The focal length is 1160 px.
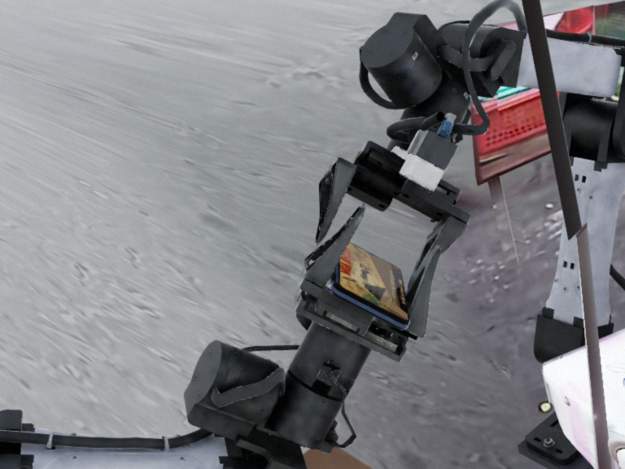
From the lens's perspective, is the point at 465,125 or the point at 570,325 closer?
the point at 465,125

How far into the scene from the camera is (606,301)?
1.366 meters

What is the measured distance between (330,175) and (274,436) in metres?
0.248

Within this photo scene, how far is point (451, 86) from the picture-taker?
1.123 metres

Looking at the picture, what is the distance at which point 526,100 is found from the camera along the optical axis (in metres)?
2.424

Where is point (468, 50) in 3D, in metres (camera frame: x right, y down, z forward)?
(0.138, -0.162, 1.025)

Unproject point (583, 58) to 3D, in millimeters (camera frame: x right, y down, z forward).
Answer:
(292, -189, 1248)

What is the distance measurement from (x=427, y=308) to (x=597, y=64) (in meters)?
0.428

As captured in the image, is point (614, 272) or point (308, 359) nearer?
point (308, 359)

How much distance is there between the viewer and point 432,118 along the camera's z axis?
1.026m

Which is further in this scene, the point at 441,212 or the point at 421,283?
the point at 441,212

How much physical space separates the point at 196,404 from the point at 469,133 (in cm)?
33.6

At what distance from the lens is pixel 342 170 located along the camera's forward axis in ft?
3.489

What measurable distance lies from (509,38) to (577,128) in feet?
0.737

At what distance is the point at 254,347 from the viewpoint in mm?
1065

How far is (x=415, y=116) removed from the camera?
3.642 feet

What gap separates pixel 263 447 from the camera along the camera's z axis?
100.3cm
